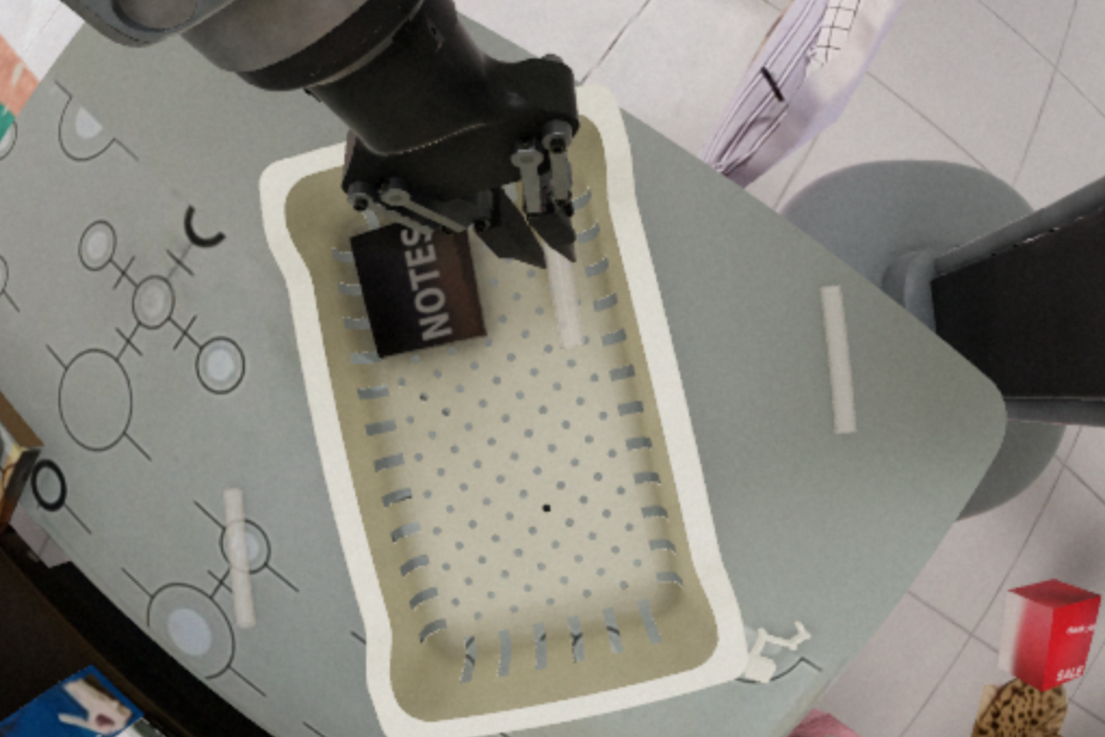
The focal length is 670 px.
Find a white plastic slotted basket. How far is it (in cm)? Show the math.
Pixel: (304, 185)
Opposite edges: (322, 463), (679, 379)
Size in the image = √((679 - 322)² + (463 - 379)²) = 367 px
Actual size ≈ 18.5 cm
Depth = focal length · actual size / size in the image = 670 · 18.5 / 367 = 33.8 cm
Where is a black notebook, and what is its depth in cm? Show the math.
Pixel: (419, 278)
Opposite edges: (364, 296), (476, 272)
Size in the image = √((476 - 364)² + (296 - 272)²) = 115 px
Actual size ≈ 6.7 cm
Depth = focal length · actual size / size in the image = 670 · 6.7 / 115 = 39.0 cm
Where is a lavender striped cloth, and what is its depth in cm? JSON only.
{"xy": [800, 89], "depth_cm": 92.2}
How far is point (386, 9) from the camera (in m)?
0.14
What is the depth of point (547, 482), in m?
0.37
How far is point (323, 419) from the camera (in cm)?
31.8
